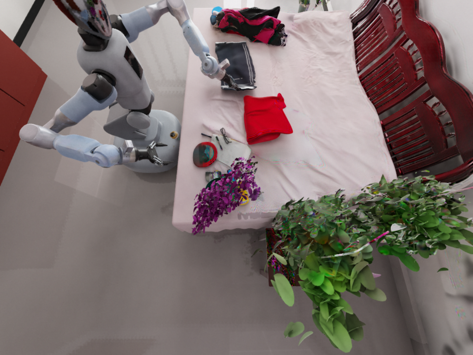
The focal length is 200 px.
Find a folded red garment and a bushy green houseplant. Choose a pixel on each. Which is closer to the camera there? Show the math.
Folded red garment: at (264, 117), depth ~ 135.5 cm
Bushy green houseplant: at (336, 259), depth ~ 68.2 cm
Depths: 68.2 < 135.5
Closer: bushy green houseplant
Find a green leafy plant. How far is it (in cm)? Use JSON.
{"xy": [390, 215], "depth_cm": 88.1}
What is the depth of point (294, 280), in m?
1.102
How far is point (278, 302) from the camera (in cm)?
147.9
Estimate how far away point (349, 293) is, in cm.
151.3
